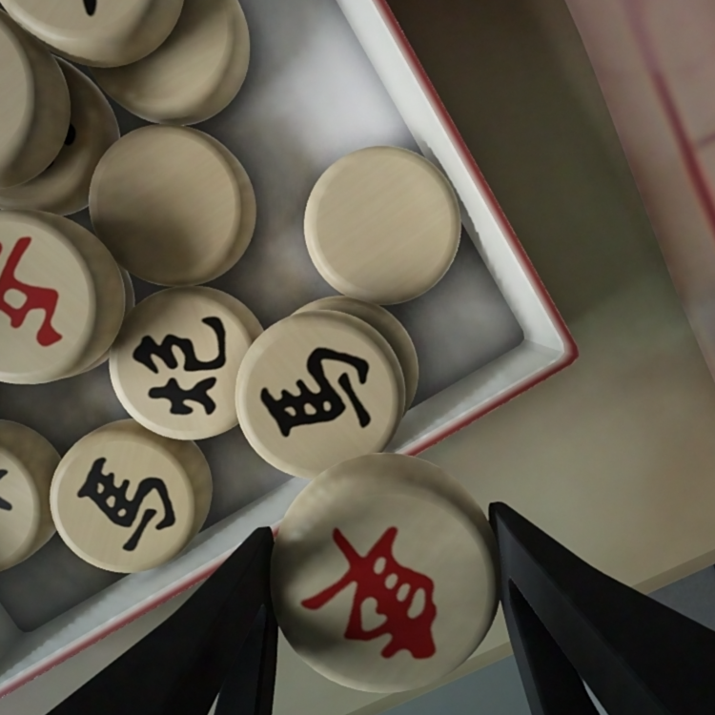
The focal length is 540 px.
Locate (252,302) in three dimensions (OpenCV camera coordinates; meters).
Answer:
(-0.033, -0.018, 0.171)

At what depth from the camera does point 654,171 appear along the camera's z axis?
0.537 feet

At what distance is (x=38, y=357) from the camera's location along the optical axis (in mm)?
141

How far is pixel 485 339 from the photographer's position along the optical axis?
172 millimetres

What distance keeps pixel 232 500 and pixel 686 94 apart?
0.635 feet

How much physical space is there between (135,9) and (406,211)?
8.4 centimetres

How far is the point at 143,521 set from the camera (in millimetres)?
164

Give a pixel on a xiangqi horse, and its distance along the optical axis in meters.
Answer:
(135, 511), 0.163 meters

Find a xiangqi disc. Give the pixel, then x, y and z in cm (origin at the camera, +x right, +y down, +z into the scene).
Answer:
(150, 213), at (-5.8, -4.1, 15.1)

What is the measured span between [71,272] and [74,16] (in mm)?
62

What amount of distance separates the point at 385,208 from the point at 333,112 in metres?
0.04

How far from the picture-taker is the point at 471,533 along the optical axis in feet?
0.34

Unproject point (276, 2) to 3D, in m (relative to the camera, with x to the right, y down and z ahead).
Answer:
(-0.024, -0.107, 0.158)

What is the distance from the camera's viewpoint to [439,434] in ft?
0.47

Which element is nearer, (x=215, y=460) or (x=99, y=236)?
(x=99, y=236)

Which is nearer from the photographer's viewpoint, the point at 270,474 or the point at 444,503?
the point at 444,503

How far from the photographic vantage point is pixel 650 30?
158 millimetres

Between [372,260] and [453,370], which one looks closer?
[372,260]

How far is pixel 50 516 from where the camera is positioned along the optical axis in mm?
167
